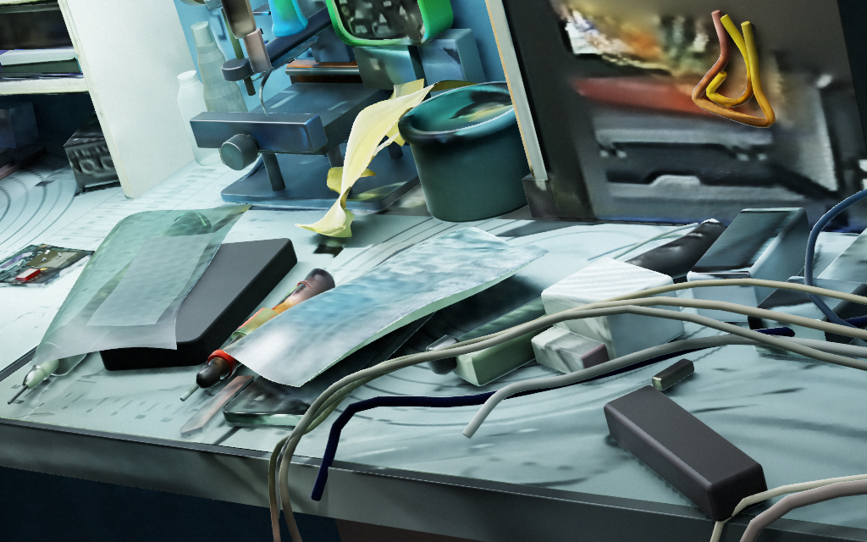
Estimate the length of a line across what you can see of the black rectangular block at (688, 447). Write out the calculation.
Actual span ≈ 3.1 cm
Opposite edges: (664, 479), (706, 425)
Span in pixels = √((706 − 664)² + (479 − 425)²) = 68 px
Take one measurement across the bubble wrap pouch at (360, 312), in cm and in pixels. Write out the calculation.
Actual span ≈ 16.2 cm
Opposite edges: (252, 369), (501, 239)
Span in pixels = √((501 − 252)² + (369 − 239)²) = 281 px
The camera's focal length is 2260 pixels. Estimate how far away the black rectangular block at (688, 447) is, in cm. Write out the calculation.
Depth = focal length × actual span / span in pixels = 2260 × 3.1 / 68 = 103.0 cm
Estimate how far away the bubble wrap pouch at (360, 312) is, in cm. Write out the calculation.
Depth = focal length × actual span / span in pixels = 2260 × 16.2 / 281 = 130.3 cm
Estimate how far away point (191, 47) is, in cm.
160.4
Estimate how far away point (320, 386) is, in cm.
119.3
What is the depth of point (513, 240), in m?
1.324
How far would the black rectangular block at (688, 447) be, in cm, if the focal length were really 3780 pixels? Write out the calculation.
Depth = focal length × actual span / span in pixels = 3780 × 3.1 / 68 = 172.3 cm
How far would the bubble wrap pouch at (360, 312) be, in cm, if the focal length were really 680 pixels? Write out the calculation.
Depth = focal length × actual span / span in pixels = 680 × 16.2 / 281 = 39.2 cm
